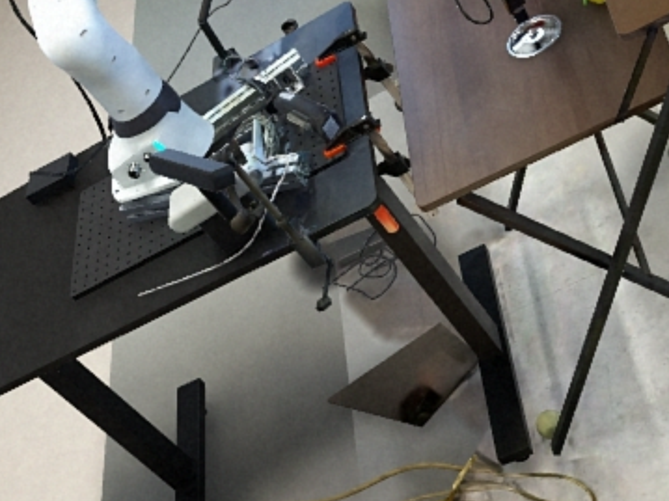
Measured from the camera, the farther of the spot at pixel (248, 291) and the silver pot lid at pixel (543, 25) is the spot at pixel (248, 291).
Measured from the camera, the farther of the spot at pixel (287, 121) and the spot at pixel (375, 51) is the spot at pixel (375, 51).
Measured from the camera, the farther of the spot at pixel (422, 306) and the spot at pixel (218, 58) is the spot at pixel (422, 306).
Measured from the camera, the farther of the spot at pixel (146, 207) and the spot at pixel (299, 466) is the spot at pixel (299, 466).
